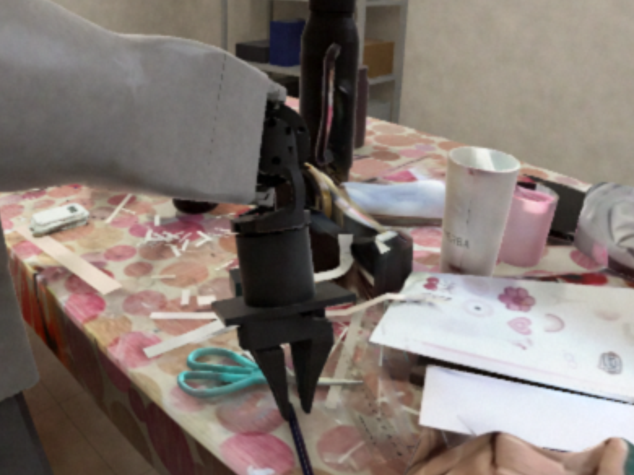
Operator: What's the straight distance from the spot at pixel 395,241 over to the white printed tall cup at 480,187?
(A) 111mm
(B) 62mm
(C) 348mm
(D) 196mm
Robot: A
Operator: Distance of the printed paper sheet at 628,342 from the lens?
(A) 530mm
(B) 1095mm
Robot: A
Operator: Which has the lower depth value, the spot at pixel 161,132 or the white printed tall cup at 480,187?
(A) the white printed tall cup at 480,187
(B) the spot at pixel 161,132
Robot: B
Operator: Between the printed paper sheet at 628,342 and the spot at pixel 82,143, what's the distance?
(A) 95mm
(B) 531mm
(C) 299mm
(D) 168mm
Robot: B
